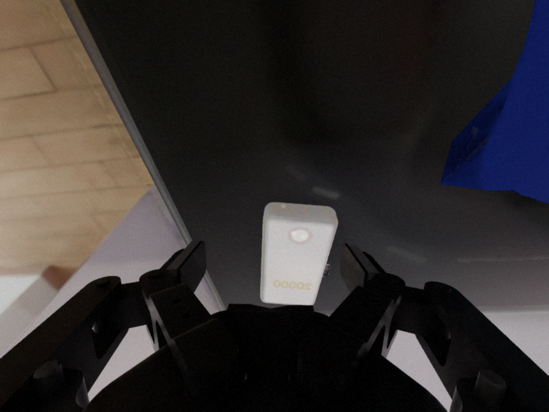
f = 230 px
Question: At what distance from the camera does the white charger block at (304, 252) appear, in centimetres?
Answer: 23.9 centimetres

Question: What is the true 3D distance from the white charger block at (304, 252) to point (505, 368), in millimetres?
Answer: 183 millimetres

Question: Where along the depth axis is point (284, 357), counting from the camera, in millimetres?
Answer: 62 millimetres

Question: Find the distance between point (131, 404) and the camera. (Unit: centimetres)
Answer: 5.0 centimetres

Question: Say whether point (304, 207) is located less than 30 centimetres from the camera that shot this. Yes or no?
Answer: Yes

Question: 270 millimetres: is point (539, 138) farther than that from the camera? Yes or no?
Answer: No

